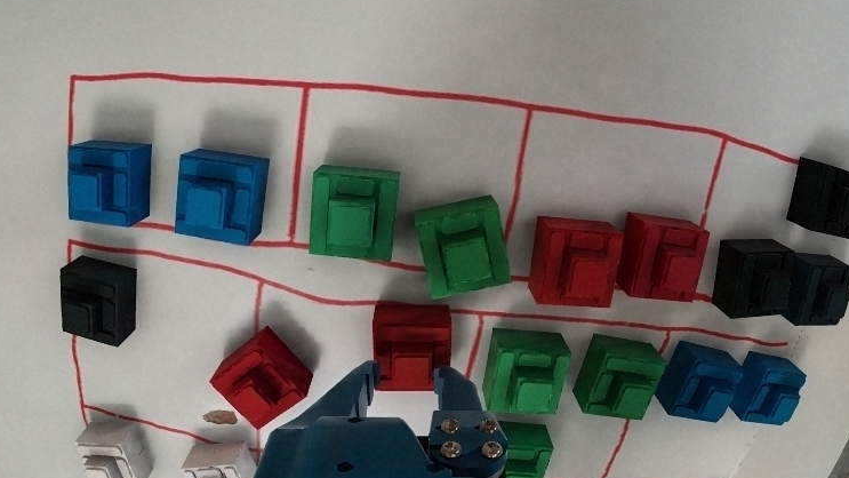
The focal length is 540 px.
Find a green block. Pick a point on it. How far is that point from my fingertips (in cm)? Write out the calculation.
Where the fingertips would meet: at (414, 365), depth ≈ 21.4 cm
Green block: at (344, 215), depth ≈ 18.5 cm
Forward = object depth − fingertip depth = 18.5 − 21.4 = -2.9 cm
Right of the fingertips ≈ -2.4 cm
Down from the fingertips ≈ -5.6 cm
Straight-line distance = √(forward² + right² + down²) = √((-2.9)² + (-2.4)² + (-5.6)²) = 6.7 cm
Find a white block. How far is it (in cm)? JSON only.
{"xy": [123, 462], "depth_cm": 23.9}
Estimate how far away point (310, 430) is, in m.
0.140
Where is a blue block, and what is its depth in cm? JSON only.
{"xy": [695, 383], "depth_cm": 22.6}
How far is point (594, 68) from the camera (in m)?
0.195
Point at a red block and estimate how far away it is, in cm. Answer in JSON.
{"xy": [681, 246], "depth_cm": 20.3}
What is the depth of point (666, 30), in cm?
18.8
